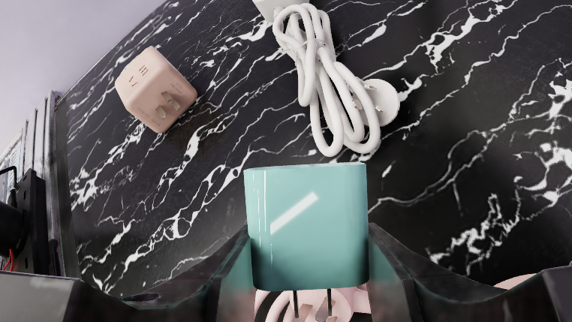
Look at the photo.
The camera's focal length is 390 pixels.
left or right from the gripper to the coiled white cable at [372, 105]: Right.
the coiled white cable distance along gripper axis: 110 mm.
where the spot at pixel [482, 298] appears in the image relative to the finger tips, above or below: Below.
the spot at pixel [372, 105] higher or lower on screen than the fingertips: Higher.
